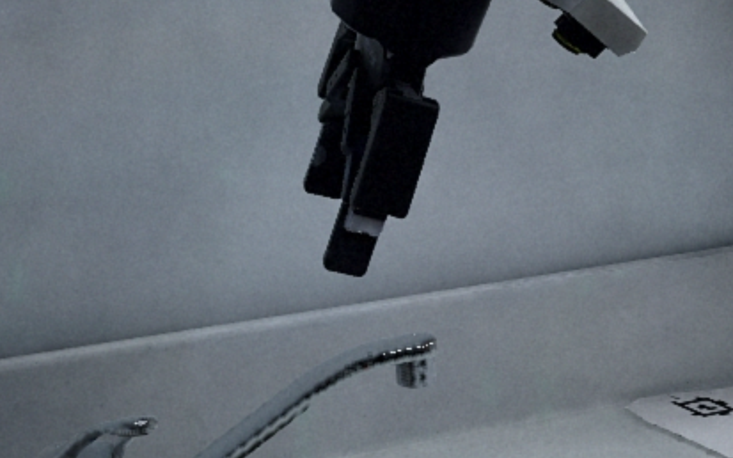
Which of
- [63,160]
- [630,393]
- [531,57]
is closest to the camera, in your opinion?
[63,160]

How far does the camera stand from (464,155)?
135.7 cm

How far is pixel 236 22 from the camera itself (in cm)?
124.1

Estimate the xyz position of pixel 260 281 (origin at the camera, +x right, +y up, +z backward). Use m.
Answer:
(-0.067, -0.033, -1.291)

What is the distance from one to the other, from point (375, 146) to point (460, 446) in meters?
0.46

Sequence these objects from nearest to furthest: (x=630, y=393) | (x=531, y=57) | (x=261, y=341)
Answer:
(x=261, y=341) < (x=531, y=57) < (x=630, y=393)

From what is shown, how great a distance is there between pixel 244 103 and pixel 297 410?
23.9 cm

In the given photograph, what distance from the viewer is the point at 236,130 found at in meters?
1.26

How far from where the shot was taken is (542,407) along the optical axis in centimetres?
142.6

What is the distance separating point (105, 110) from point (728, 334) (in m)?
0.54

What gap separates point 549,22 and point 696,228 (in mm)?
214

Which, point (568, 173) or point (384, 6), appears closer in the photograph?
point (384, 6)

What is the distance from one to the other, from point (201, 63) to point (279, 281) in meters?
0.15

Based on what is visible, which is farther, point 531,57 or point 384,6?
point 531,57

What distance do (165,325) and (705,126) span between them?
0.44 m

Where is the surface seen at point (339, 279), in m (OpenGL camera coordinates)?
(-0.017, -0.033, -1.325)

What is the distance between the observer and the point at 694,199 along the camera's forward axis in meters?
1.48

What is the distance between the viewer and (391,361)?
1.11 m

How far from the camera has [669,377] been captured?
1486 millimetres

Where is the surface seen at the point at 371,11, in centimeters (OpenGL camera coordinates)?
(0.2, 10.3, -97.0)

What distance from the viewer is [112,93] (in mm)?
1206

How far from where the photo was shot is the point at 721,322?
4.928ft
